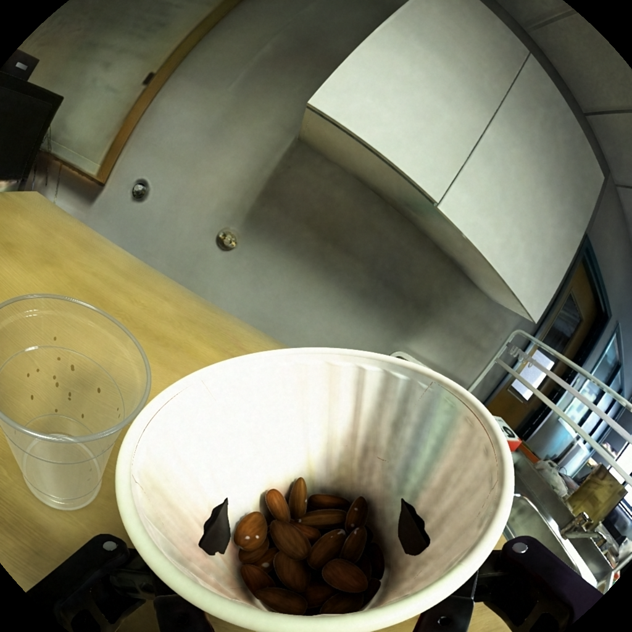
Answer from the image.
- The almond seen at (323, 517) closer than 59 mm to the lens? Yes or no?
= No
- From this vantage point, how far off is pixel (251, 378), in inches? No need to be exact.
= 4
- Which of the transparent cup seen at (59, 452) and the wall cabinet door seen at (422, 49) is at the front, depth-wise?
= transparent cup
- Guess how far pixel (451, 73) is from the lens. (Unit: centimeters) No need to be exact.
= 45
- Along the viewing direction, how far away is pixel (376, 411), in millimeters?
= 107
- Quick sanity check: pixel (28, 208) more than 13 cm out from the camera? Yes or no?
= Yes
